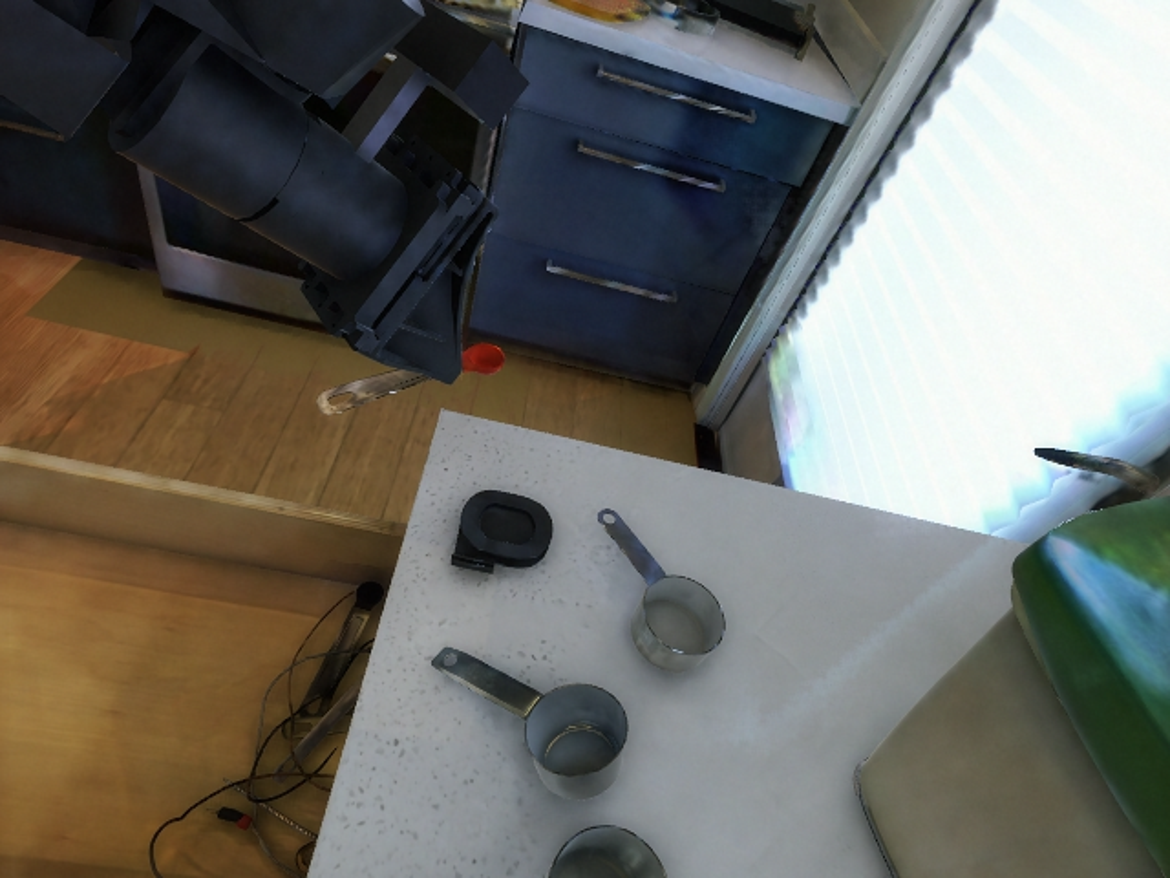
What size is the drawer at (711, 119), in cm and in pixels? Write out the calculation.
Physical size: about 64.9 cm
Endpoints: (521, 65), (818, 150)
Size in pixels = sqrt((818 - 521)^2 + (150 - 65)^2) = 309 px
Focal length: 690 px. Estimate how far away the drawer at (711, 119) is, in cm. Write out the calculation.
Distance = focal length * physical size / size in pixels = 690 * 64.9 / 309 = 144.9 cm
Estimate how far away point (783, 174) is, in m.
1.53
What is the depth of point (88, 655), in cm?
50.2
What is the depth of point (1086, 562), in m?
0.28
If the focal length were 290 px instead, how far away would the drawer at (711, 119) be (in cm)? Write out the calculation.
Distance = focal length * physical size / size in pixels = 290 * 64.9 / 309 = 60.9 cm
